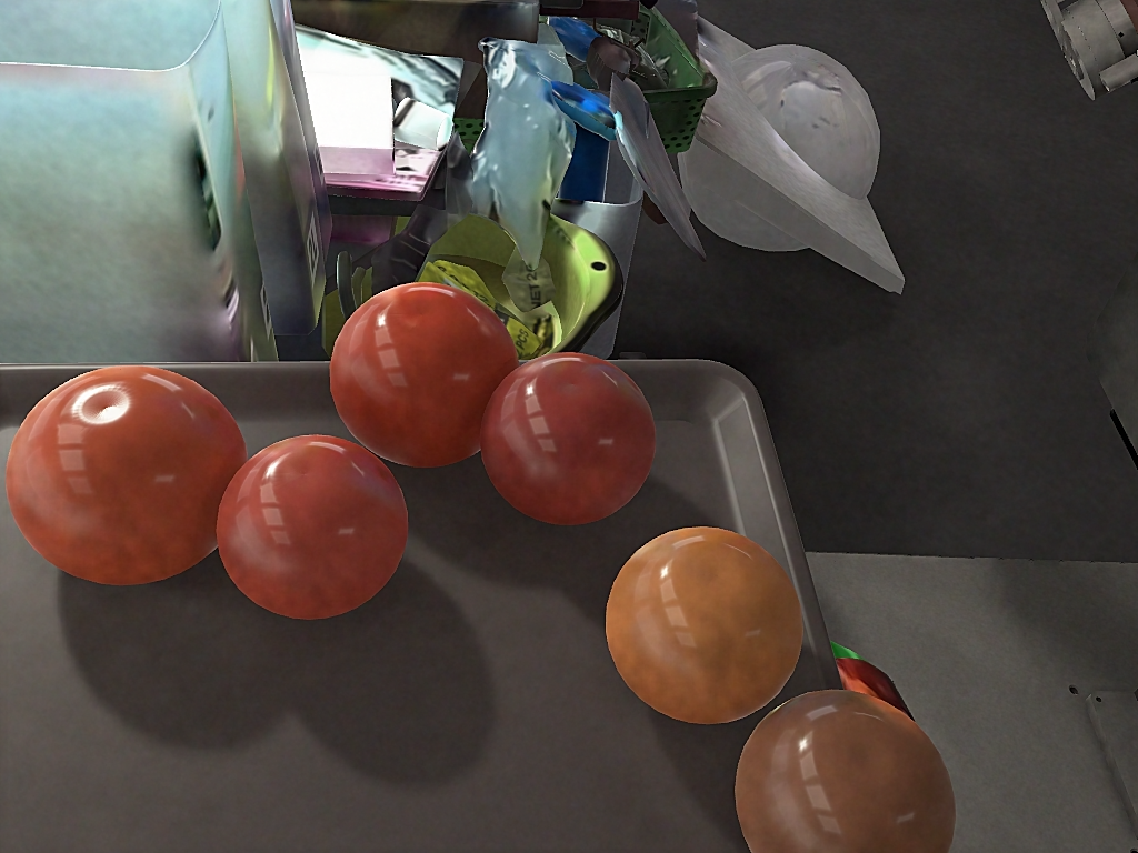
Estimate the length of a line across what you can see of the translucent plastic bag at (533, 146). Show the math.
Physical size ≈ 8.2 cm
Edge pixels: (475, 142), (573, 149)
Size in the image = √((573 - 475)² + (149 - 142)²) = 98 px
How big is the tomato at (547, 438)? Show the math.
Physical size ≈ 4.2 cm
Edge pixels: (480, 438), (655, 438)
Size in the image = 655 - 480 = 175 px
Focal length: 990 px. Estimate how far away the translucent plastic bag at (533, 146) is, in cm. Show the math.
Depth = focal length × physical size / size in the image = 990 × 8.2 / 98 = 82.8 cm
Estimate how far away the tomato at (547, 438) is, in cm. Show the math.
Depth = focal length × physical size / size in the image = 990 × 4.2 / 175 = 23.8 cm
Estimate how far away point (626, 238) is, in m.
0.874
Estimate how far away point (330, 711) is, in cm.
21.6
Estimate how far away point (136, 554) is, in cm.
21.5
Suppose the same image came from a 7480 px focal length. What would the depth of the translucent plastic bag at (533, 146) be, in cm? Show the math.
Depth = focal length × physical size / size in the image = 7480 × 8.2 / 98 = 625.9 cm
